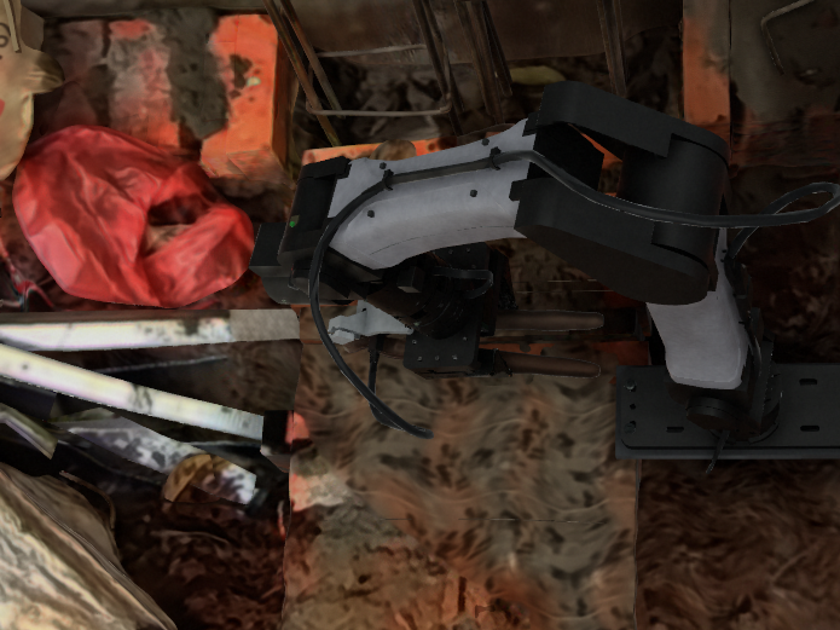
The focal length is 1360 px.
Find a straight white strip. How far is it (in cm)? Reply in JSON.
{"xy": [242, 327], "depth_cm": 134.5}
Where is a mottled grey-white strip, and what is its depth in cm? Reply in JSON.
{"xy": [231, 481], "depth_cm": 128.5}
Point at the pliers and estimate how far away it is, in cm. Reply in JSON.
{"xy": [586, 322], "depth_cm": 112.4}
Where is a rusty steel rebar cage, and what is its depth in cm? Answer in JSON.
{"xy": [490, 105], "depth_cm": 137.9}
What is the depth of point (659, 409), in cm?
114.6
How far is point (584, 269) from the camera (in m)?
0.79
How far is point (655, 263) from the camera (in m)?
0.76
